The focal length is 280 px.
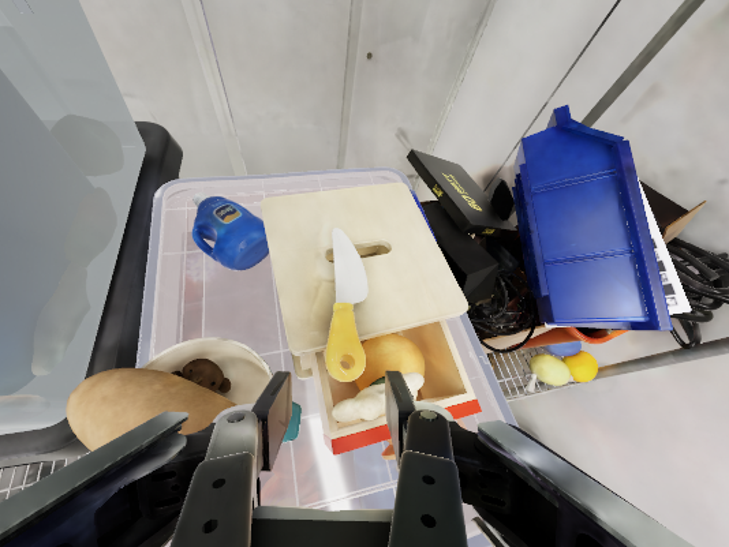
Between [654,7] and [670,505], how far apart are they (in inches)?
41.31

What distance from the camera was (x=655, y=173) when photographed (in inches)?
24.60

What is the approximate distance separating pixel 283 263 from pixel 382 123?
1.19 meters

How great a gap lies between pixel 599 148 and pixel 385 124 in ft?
3.05

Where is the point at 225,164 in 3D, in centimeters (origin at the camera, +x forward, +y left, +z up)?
(116.9, 60.9, 46.3)

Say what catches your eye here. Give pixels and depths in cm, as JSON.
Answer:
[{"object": "blue tray", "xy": [559, 206], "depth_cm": 47.1}, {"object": "flat black box", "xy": [442, 172], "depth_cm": 62.8}, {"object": "knife", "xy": [339, 338], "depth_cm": 18.0}]

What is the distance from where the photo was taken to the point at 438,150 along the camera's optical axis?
4.436ft

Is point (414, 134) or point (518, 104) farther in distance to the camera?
point (414, 134)

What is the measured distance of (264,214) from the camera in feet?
0.80

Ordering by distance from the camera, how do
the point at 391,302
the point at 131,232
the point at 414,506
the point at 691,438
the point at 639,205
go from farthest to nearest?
the point at 691,438 > the point at 639,205 > the point at 131,232 > the point at 391,302 > the point at 414,506

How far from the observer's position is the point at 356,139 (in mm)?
1253

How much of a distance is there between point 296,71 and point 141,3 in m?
0.43

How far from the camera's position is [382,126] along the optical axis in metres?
1.23

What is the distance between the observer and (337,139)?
1226 millimetres

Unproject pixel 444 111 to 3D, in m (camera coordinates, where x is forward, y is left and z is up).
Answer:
(1.257, -0.324, 0.691)

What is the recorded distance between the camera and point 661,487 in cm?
66.1

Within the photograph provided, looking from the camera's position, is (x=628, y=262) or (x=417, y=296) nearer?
(x=417, y=296)

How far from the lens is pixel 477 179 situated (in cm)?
113.0
